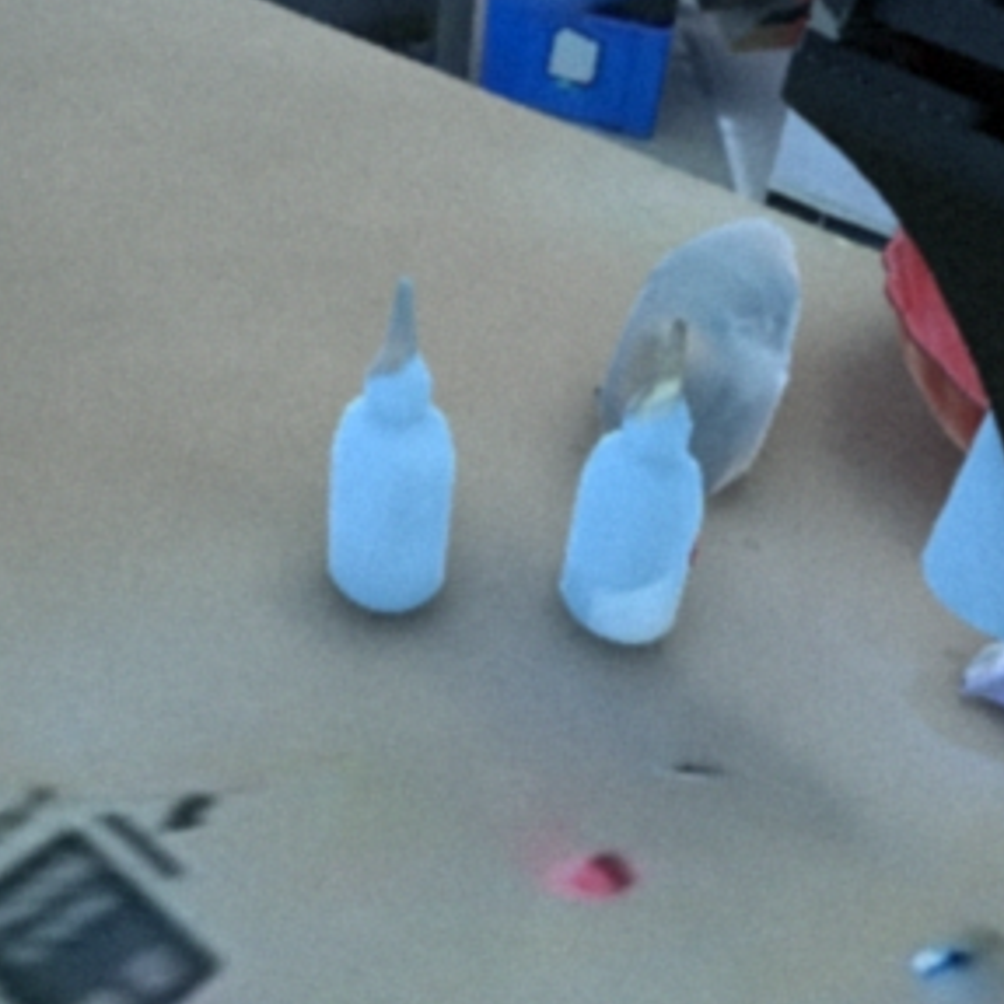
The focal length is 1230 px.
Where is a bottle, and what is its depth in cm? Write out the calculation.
Position in the image: (631, 568)
Edge pixels: (584, 468), (703, 490)
Size in pixels = sqrt((703 - 584)**2 + (490 - 468)**2) = 121 px
Real size ~ 3.7 cm
Distance = focal length * real size / size in pixels = 1230 * 3.7 / 121 = 37.6 cm
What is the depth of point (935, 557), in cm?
32.2
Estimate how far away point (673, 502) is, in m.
0.365
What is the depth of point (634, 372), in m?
0.444
